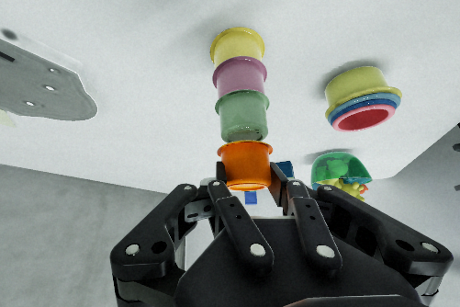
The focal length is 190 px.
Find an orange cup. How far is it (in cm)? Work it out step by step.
Location: (236, 154)
Endpoints: (225, 165), (269, 165)
Size in the image = 269 - 225 = 44 px
True size ~ 3.6 cm
Distance = focal length * true size / size in the image = 190 * 3.6 / 44 = 15.5 cm
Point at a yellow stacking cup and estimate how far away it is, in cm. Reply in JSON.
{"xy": [244, 41], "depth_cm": 19.2}
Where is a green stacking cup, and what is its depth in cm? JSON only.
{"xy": [243, 123], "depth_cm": 15.7}
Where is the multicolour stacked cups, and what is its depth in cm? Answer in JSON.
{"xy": [347, 82], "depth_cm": 24.4}
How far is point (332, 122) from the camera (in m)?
0.264
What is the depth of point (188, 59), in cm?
23.4
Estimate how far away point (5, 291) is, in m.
0.587
